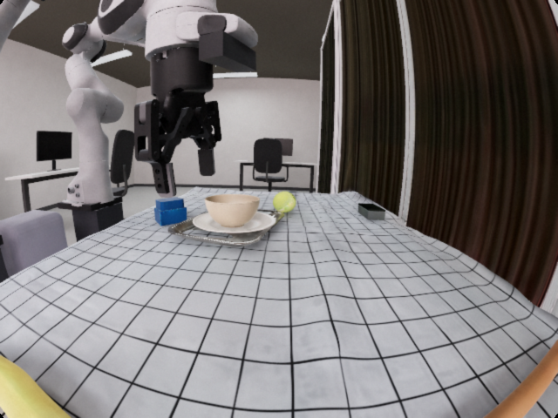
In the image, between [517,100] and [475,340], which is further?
[517,100]

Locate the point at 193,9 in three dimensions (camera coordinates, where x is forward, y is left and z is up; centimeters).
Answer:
(17.4, 8.8, 20.7)

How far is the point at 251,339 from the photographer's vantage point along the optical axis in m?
0.188

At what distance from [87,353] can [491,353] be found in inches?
14.18

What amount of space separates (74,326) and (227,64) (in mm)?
308

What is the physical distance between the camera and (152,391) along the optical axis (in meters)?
0.115

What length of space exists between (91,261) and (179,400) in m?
0.286

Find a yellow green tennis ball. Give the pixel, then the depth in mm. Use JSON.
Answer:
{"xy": [283, 204], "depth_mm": 649}

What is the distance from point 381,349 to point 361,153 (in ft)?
2.772

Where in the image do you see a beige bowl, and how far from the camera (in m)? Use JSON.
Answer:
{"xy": [225, 205], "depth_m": 0.445}

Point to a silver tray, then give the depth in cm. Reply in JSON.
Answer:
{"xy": [254, 236], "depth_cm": 45.5}

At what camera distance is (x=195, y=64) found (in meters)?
0.206

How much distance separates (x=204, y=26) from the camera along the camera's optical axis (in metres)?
0.176

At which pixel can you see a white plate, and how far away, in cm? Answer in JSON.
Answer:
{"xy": [267, 221], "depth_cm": 52.0}

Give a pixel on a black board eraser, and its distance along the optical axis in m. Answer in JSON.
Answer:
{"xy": [368, 209], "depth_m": 0.601}

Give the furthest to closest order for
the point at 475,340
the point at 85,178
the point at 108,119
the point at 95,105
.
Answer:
the point at 108,119, the point at 85,178, the point at 95,105, the point at 475,340

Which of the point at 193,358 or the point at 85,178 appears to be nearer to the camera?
the point at 193,358

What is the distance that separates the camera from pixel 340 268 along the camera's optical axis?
32.1 cm

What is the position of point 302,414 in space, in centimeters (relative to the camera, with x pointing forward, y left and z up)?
(10.9, -1.4, -12.8)

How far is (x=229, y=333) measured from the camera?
0.631 ft

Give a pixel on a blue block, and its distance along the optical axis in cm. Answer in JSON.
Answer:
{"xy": [163, 216], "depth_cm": 49.1}

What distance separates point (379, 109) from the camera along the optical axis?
0.751m

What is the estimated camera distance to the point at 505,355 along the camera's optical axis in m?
0.119
